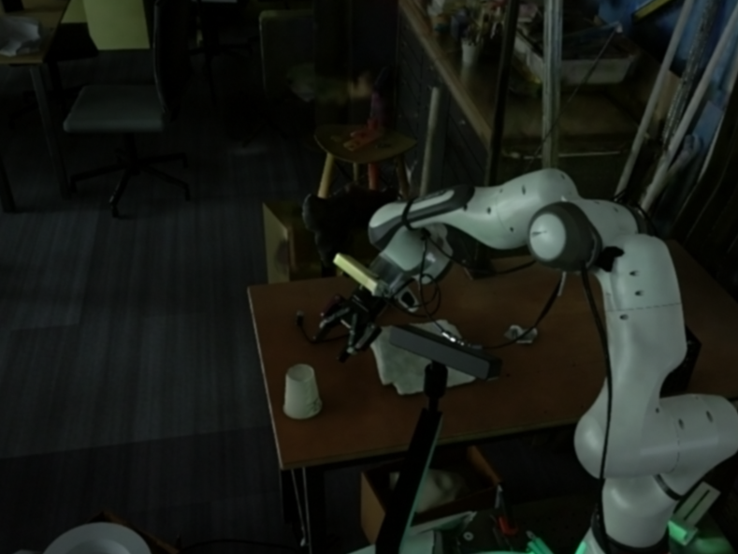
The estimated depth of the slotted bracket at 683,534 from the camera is one hundred forty-three centimetres.
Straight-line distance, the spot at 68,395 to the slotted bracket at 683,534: two hundred twenty-two centimetres.
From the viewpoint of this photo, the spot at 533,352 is one hundred seventy-eight centimetres away.
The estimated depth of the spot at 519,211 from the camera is one hundred twenty-eight centimetres.
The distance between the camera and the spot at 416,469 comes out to one hundred five centimetres.
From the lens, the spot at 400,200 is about one hundred fifty-six centimetres away.
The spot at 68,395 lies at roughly two hundred eighty-nine centimetres from the camera.
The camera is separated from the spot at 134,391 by two hundred ninety-one centimetres.
